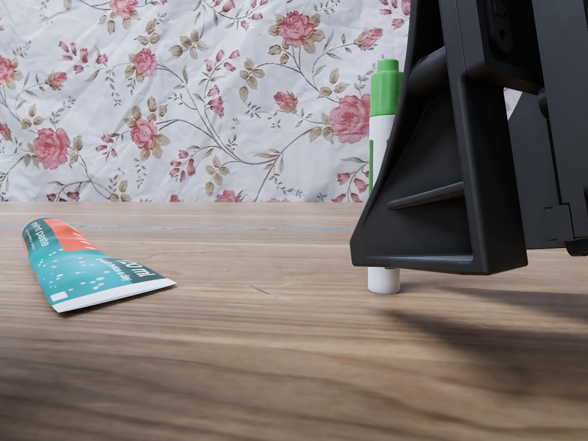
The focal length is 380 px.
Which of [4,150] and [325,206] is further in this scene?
[4,150]

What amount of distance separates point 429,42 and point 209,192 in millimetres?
625

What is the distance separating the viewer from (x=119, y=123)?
73.0cm

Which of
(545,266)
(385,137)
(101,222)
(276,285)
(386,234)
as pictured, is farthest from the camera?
(101,222)

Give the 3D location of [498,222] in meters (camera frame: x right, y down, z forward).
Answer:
(0.055, 0.000, 0.101)

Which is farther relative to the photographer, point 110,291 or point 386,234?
point 110,291

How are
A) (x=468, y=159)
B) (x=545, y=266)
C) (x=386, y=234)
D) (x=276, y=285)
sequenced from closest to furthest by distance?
(x=468, y=159) < (x=386, y=234) < (x=276, y=285) < (x=545, y=266)

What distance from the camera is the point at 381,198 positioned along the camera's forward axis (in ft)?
0.498

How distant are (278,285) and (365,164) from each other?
46.6 centimetres

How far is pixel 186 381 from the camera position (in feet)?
0.411

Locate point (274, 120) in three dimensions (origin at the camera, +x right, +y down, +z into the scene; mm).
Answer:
(-36, -180, 678)

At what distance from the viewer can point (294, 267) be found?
0.849 feet

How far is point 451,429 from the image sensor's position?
0.331 feet

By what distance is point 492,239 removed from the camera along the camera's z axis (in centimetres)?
9.9

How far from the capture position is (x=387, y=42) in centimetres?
62.0

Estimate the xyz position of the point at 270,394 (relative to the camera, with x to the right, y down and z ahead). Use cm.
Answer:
(-0.7, 5.4, 11.7)

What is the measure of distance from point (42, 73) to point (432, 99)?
0.848 metres

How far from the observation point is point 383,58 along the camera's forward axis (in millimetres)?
622

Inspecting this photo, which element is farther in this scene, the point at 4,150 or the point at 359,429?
the point at 4,150

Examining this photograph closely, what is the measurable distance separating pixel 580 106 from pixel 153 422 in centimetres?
13.6

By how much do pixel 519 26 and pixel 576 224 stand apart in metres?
0.060

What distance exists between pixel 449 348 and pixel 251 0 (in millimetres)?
684

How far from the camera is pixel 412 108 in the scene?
128 mm
